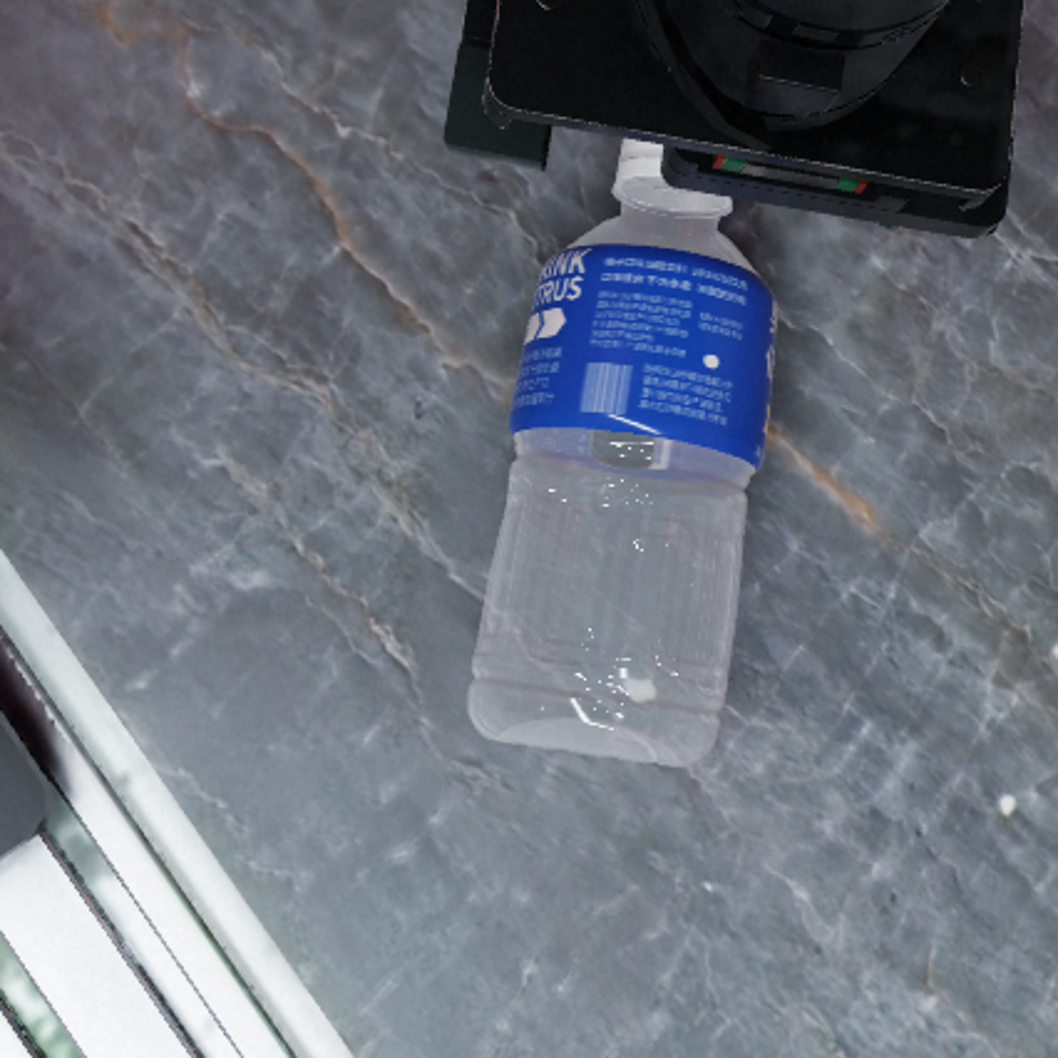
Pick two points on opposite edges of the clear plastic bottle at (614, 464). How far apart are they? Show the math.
Actual size ~ 5.7 cm
Endpoints: (517, 450), (747, 485)
Size in pixels = sqrt((747 - 517)**2 + (485 - 450)**2) = 233 px
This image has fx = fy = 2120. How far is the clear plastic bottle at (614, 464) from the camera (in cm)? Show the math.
Distance from the camera = focal length * actual size / size in pixels = 2120 * 5.7 / 233 = 51.9 cm
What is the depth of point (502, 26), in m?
0.399
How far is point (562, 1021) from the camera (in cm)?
53.0
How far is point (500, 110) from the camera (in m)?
0.400
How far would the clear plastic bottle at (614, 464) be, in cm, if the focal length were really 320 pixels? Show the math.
Distance from the camera = focal length * actual size / size in pixels = 320 * 5.7 / 233 = 7.8 cm
